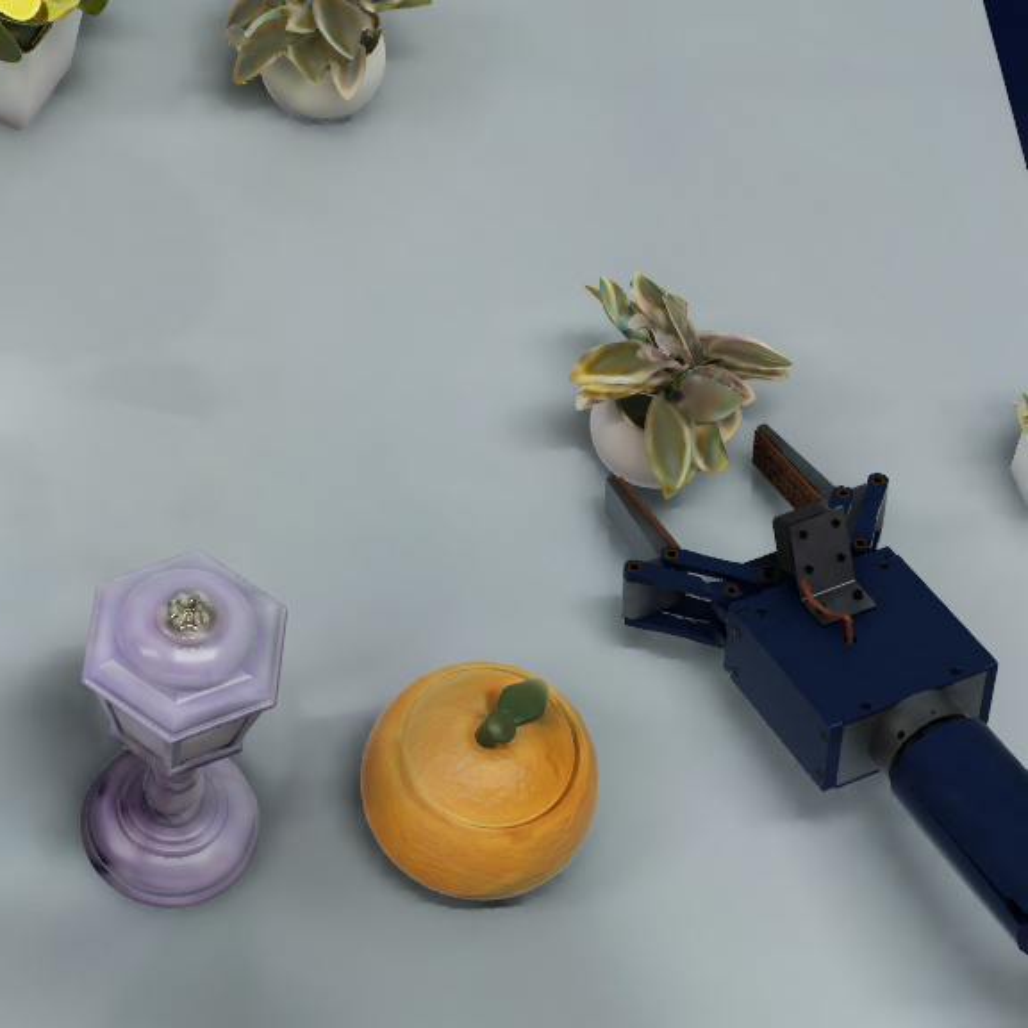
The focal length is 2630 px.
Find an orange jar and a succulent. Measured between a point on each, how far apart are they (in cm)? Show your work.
Orange jar: at (548, 837), depth ≈ 107.2 cm
Succulent: at (689, 402), depth ≈ 117.8 cm
Offset in the image plane ≈ 19.6 cm
Depth offset = 117.8 − 107.2 = 10.6 cm
Straight-line distance = √(offset in the image plane² + depth offset²) = √(19.6² + 10.6²) = 22.3 cm
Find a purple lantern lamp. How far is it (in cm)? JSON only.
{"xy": [174, 845], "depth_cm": 108.9}
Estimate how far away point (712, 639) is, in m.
1.146
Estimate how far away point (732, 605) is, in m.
1.117
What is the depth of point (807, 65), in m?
1.377
